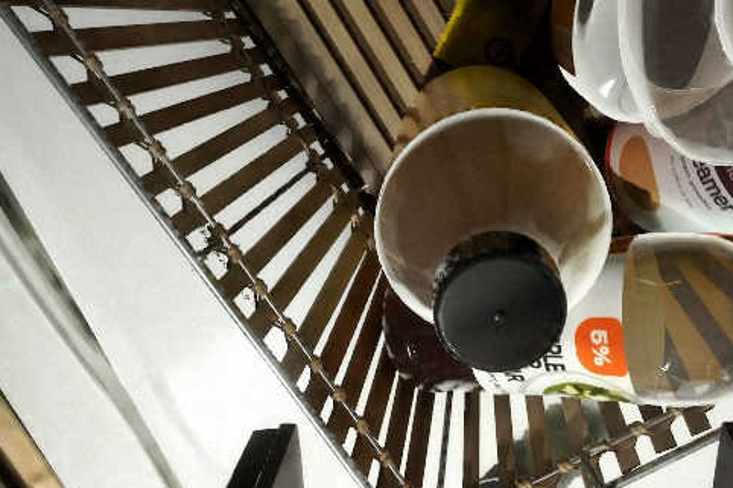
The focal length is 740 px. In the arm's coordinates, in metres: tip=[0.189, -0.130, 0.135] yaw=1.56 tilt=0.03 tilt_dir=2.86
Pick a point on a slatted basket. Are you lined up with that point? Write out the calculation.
Slatted basket: pixel (295, 35)
Where the gripper would land: (492, 339)
Error right in the image ≈ -0.078 m
Error up in the image ≈ 0.052 m
Image right, in the arm's axes = (cos(yaw), sin(yaw)) = (cos(1.56), sin(1.56)) = (0.011, 1.000)
Image up, in the arm's axes = (-sin(yaw), cos(yaw)) = (-1.000, 0.011)
Move = error right × image right + error up × image up = -0.078 × (0.011, 1.000) + 0.052 × (-1.000, 0.011) = (-0.053, -0.077) m
Goal = tip + move = (0.189, -0.130) + (-0.053, -0.077) = (0.136, -0.207) m
Distance to move = √((-0.053)² + (-0.077)²) = 0.093 m
Lined up (within 0.02 m)? 0.093 ≥ 0.02, so no
